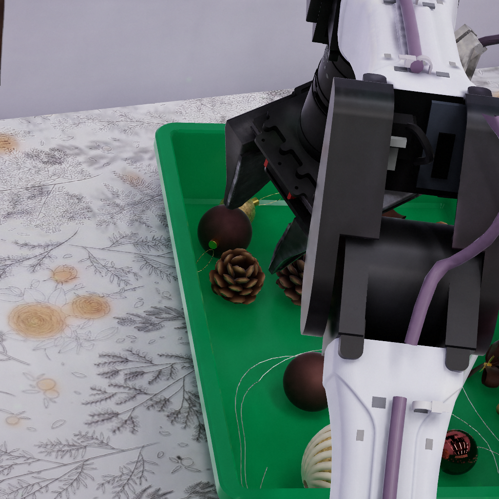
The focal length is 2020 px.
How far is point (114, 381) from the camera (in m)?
1.355
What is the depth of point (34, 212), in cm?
149.1
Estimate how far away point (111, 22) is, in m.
1.572
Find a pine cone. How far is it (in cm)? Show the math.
Position in the image: (230, 281)
Edges: (224, 299), (251, 254)
Size in the image = sqrt((251 - 224)^2 + (299 - 254)^2) = 52 px
Actual size ≈ 3.8 cm
Distance = focal length * actual size / size in the image = 2020 * 3.8 / 52 = 147.6 cm
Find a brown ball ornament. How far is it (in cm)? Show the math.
Position in the image: (220, 239)
Edges: (199, 242), (249, 219)
Size in the image = sqrt((249 - 199)^2 + (242 - 219)^2) = 55 px
Actual size ≈ 3.9 cm
Distance = focal length * actual size / size in the image = 2020 * 3.9 / 55 = 143.2 cm
